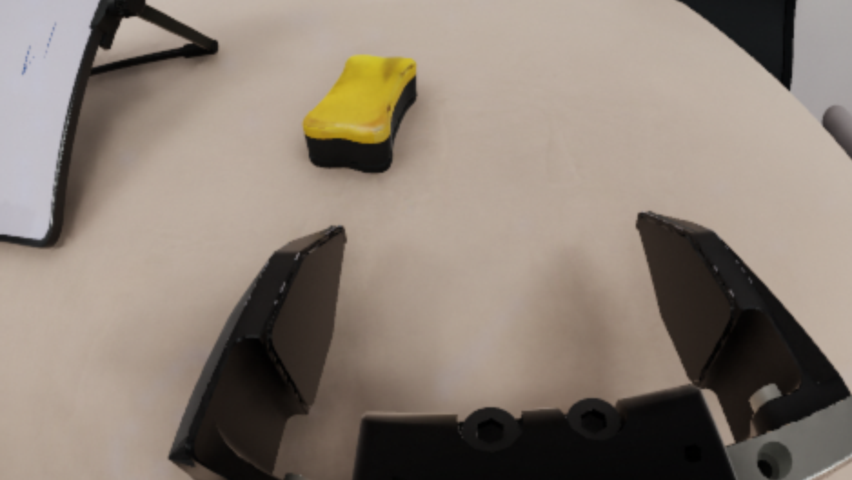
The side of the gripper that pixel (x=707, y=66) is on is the right.
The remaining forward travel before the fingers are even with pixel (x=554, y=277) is 6 millimeters.
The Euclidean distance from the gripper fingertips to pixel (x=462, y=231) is 31 millimeters.
